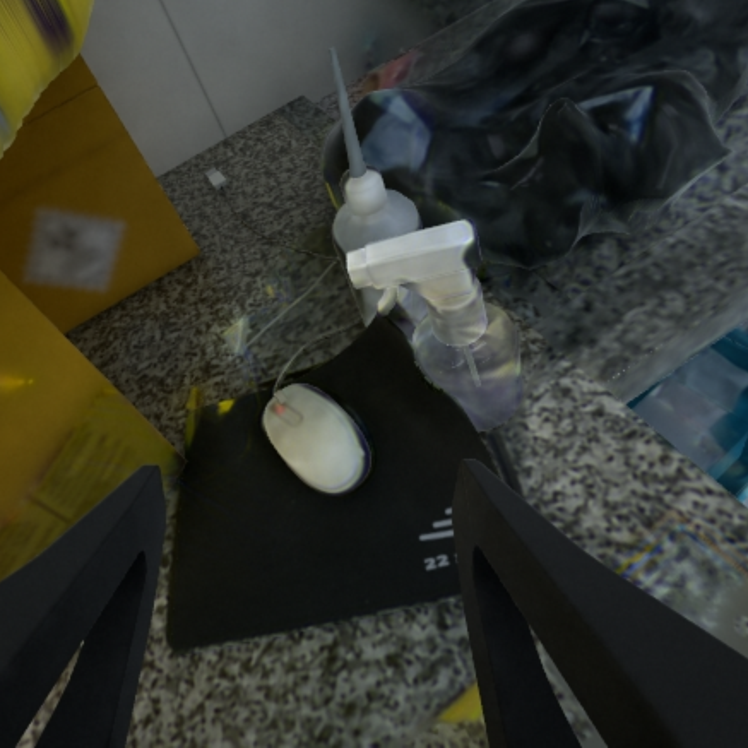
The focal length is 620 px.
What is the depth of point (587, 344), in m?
0.405
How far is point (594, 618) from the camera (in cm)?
6.4
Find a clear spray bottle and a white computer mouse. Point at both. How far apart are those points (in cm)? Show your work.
Clear spray bottle: at (490, 387), depth: about 35.2 cm
White computer mouse: at (338, 459), depth: about 37.7 cm
Gap in the image plane: about 9.7 cm
Depth gap = 37.7 - 35.2 = 2.5 cm
Distance = sqrt(gap in the image plane^2 + depth gap^2) = sqrt(9.7^2 + 2.5^2) = 10.0 cm
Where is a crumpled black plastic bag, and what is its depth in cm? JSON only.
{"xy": [509, 134], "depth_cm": 46.2}
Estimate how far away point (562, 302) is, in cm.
43.3
